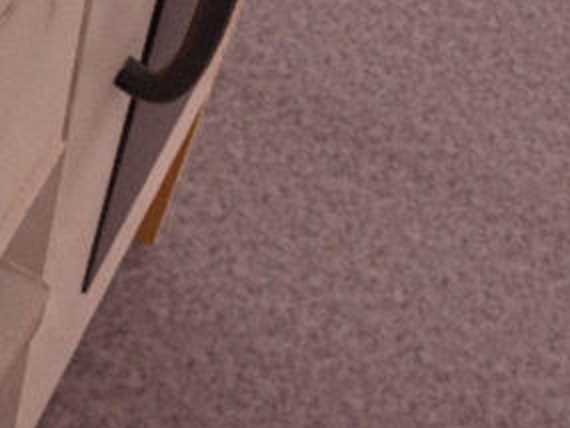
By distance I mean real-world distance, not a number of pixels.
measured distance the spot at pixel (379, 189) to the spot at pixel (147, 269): 21.5 cm
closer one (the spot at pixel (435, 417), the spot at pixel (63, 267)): the spot at pixel (63, 267)
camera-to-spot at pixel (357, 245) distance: 87.0 cm
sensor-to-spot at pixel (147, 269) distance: 80.7 cm
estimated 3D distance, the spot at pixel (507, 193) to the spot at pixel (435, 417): 22.6 cm
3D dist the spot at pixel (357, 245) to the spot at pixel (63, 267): 53.5 cm
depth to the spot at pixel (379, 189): 90.3 cm
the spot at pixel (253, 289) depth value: 82.4 cm
